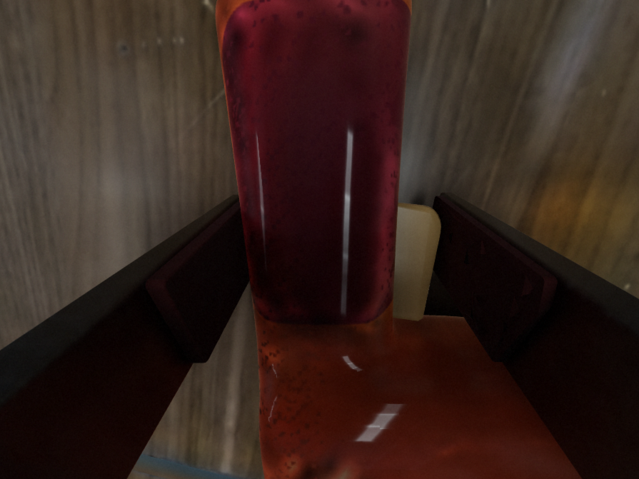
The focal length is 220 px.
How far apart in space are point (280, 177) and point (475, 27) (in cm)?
8.6

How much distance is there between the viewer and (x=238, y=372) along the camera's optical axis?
11.8cm

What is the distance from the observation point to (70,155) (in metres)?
0.107

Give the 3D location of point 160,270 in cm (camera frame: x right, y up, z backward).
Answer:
(-2.6, -0.6, -3.8)

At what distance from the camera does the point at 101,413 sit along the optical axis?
0.028 meters

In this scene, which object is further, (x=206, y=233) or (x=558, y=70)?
(x=558, y=70)

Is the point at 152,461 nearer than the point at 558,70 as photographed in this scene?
No

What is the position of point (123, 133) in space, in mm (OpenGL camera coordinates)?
(-81, 43, -101)

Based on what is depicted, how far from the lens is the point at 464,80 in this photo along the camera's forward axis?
0.077 meters

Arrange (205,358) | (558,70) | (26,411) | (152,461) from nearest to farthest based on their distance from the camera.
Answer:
(26,411) < (205,358) < (558,70) < (152,461)

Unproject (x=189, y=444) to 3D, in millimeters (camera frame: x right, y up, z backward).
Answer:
(-79, -128, -134)

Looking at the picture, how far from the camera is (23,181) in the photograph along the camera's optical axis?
0.113 meters

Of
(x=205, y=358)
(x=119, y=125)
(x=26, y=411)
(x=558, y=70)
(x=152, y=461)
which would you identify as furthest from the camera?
(x=152, y=461)

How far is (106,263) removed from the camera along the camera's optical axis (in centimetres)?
11.6

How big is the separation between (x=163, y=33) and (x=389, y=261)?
0.117 meters

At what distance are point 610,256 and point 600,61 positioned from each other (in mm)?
70

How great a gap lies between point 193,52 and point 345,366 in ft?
0.397

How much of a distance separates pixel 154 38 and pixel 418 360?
14.3 cm

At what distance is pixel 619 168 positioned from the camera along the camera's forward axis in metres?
0.074

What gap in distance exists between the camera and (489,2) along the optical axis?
0.073m

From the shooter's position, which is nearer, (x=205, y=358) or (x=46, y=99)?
(x=205, y=358)

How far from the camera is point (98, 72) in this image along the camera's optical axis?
97 mm

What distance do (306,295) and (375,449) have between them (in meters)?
0.039
